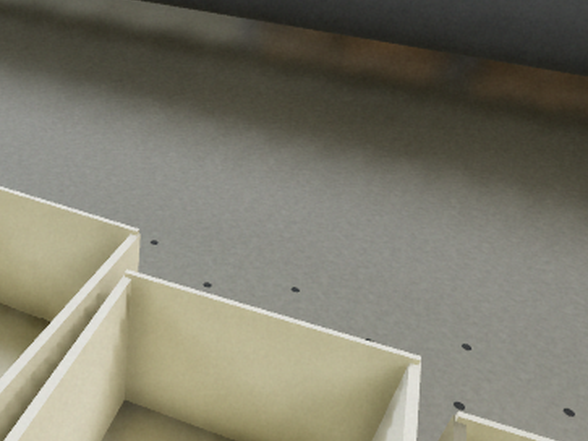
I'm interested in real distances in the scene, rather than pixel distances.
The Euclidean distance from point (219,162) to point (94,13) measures 41.1cm.
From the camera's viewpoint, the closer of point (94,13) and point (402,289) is point (402,289).
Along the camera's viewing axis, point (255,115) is 53.4cm out.
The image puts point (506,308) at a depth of 36.3cm.
